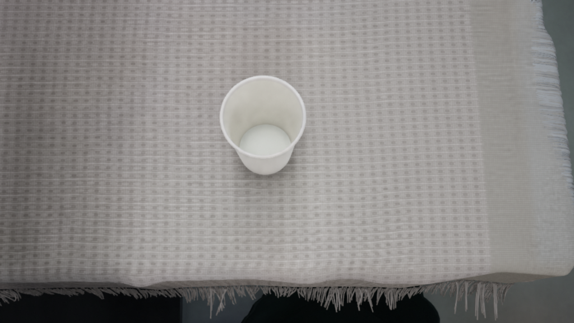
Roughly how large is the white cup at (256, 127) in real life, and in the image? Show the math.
Physical size: about 8.4 cm
Edge pixels: (241, 159), (282, 79)
Apparent size = sqrt((282 - 241)^2 + (159 - 79)^2) = 90 px
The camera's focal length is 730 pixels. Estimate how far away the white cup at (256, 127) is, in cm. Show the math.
Distance = focal length * physical size / apparent size = 730 * 8.4 / 90 = 68.1 cm
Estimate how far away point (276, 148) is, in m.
0.723
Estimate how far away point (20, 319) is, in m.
1.228
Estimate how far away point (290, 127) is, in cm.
70.2
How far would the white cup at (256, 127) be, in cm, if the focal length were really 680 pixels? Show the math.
Distance = focal length * physical size / apparent size = 680 * 8.4 / 90 = 63.5 cm
